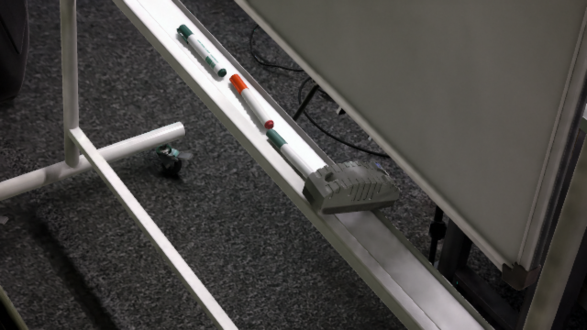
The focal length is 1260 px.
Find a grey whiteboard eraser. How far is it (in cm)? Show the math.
Pixel: (333, 197)
Opposite edges: (301, 192), (394, 182)
Apparent size = √((394 - 301)² + (192 - 182)²) = 94 px
Real size ≈ 13.8 cm
Depth = focal length × real size / apparent size = 1260 × 13.8 / 94 = 185.0 cm
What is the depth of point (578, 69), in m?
1.295
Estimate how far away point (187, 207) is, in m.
2.823
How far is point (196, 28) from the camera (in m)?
2.210
